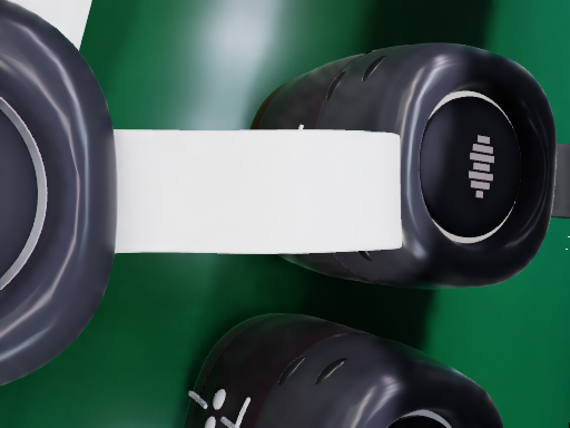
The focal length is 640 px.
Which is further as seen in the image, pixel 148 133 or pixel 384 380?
pixel 384 380

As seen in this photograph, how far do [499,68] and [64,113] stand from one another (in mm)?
185

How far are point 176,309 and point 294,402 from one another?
0.386ft

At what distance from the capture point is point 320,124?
27.6cm

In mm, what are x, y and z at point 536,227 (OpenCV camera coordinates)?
(111, 6, 285)

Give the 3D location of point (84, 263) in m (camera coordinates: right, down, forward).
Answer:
(-0.052, 0.013, 0.167)

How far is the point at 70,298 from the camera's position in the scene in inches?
6.52

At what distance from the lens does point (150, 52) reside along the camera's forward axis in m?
0.342

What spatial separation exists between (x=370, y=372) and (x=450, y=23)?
0.288 m

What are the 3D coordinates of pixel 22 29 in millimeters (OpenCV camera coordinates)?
(-65, -45, 158)

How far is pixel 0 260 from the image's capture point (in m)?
0.164

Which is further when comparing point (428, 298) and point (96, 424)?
point (428, 298)

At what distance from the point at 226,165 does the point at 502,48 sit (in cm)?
35.5

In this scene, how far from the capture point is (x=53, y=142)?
0.538ft

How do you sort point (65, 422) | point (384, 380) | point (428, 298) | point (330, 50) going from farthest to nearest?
1. point (428, 298)
2. point (330, 50)
3. point (65, 422)
4. point (384, 380)

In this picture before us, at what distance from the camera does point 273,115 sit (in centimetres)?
31.7

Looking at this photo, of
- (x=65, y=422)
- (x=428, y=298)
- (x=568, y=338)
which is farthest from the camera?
(x=568, y=338)

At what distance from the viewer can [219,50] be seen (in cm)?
36.2

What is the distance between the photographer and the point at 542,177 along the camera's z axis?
0.945 ft

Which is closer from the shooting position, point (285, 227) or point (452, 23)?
point (285, 227)

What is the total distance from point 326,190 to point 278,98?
146 millimetres

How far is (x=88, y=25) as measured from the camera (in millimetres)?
326

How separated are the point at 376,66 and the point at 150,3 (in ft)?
0.469
